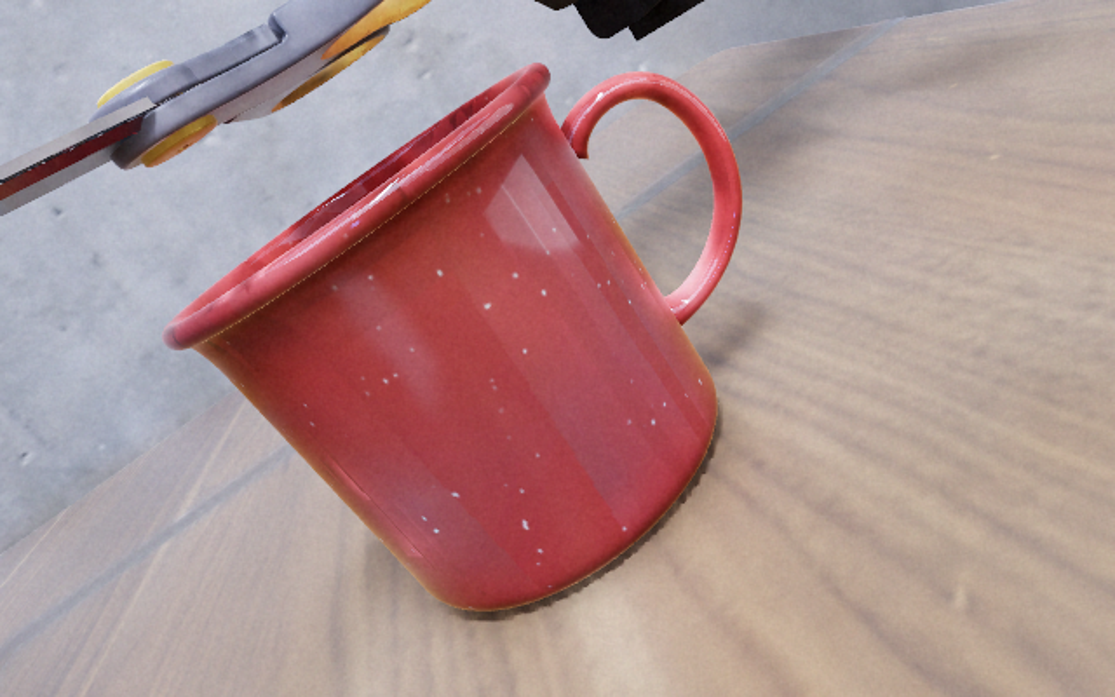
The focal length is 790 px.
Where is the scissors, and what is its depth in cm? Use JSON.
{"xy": [246, 65], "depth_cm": 14.2}
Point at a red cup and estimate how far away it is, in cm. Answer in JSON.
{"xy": [385, 356], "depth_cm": 12.8}
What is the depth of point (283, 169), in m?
0.539
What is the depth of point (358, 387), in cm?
13.0
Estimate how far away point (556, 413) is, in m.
0.137
